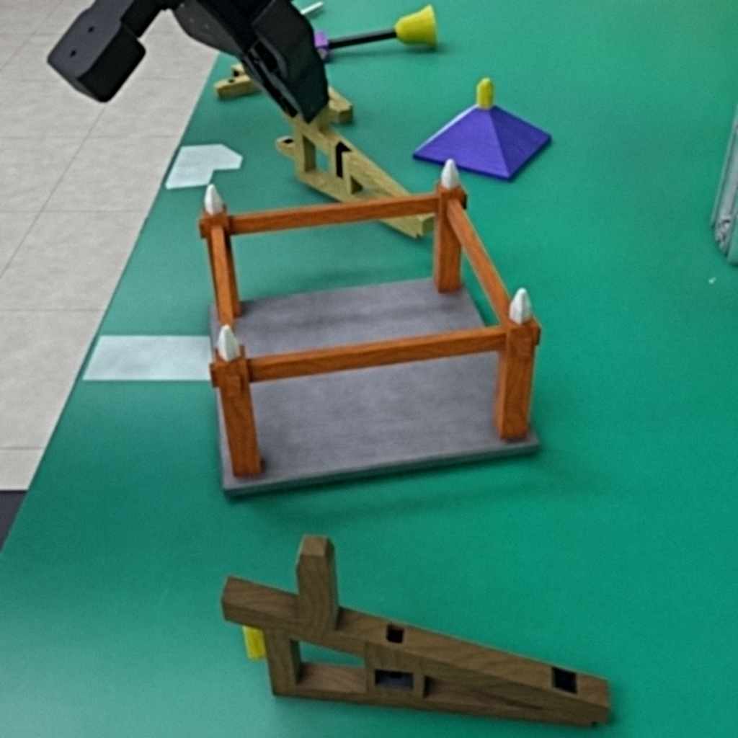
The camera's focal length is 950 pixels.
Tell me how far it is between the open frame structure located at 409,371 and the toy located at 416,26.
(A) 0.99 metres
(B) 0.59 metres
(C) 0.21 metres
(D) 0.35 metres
(B)
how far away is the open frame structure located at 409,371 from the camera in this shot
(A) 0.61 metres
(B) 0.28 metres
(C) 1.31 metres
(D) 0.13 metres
(A)
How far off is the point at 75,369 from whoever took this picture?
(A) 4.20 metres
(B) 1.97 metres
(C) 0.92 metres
(B)
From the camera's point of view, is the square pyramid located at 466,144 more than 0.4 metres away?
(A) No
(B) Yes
(B)
